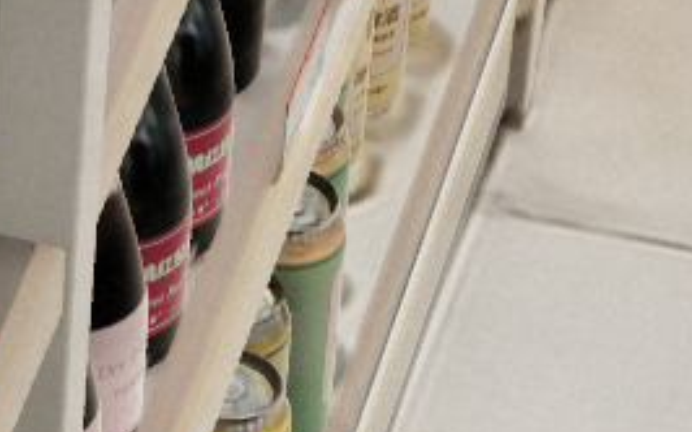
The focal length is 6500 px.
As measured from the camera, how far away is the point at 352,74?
3.518 metres

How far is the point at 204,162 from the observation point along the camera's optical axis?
284.6 centimetres

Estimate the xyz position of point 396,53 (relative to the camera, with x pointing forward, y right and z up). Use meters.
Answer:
(3.596, 0.028, 0.090)

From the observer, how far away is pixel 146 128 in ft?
9.010

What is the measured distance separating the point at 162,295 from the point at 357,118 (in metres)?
0.760

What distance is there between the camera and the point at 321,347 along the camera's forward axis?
10.929 ft

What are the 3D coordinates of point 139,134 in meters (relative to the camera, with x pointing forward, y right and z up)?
(2.745, -0.087, 0.035)

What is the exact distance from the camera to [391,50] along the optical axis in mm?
3590

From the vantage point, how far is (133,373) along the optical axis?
8.958 feet

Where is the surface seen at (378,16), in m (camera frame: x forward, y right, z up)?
(3.568, 0.018, 0.109)

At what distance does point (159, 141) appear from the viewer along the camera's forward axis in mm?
2753

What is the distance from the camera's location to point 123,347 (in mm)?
2713

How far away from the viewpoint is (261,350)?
3.225 metres
